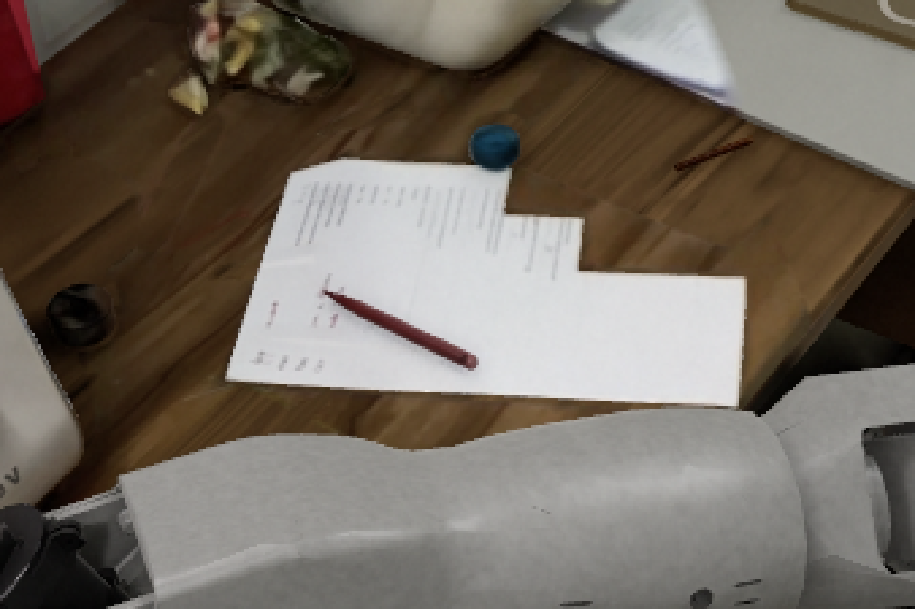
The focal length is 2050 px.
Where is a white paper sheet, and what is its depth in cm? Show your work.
Location: (678, 326)
Edge pixels: (260, 268), (746, 294)
Apparent size = √((746 - 260)² + (294 - 268)²) = 487 px
Actual size ≈ 29.7 cm
Depth = focal length · actual size / apparent size = 2050 · 29.7 / 487 = 125.0 cm
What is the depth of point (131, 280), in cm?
128.6
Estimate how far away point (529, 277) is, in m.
1.245
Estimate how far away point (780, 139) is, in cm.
132.4
